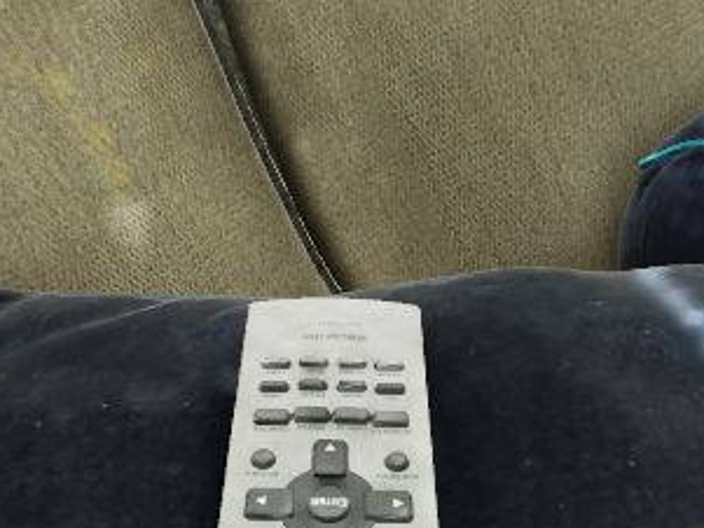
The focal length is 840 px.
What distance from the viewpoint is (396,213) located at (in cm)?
45.4

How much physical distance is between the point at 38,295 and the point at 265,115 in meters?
0.175

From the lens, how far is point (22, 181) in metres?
0.375

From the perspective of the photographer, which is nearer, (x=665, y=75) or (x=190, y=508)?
(x=190, y=508)

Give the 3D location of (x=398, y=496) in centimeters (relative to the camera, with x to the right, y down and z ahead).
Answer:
(1.1, 5.3, 18.7)

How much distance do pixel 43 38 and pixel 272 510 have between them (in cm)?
28.3

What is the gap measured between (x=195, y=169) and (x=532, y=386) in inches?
9.03

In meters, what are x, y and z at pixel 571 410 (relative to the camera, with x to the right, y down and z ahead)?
(0.060, 0.040, 0.228)

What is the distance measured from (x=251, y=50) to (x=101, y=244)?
0.425 feet

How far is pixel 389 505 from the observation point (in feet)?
0.607

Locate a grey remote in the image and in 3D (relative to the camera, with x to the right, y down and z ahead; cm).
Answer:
(335,454), at (-0.4, 4.6, 19.7)

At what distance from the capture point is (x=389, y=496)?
0.614 feet

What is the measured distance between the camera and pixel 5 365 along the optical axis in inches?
10.44

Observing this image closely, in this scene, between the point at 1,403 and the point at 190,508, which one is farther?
the point at 1,403

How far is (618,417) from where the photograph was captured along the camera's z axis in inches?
8.86

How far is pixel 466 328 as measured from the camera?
272mm

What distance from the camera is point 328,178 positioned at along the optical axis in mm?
453
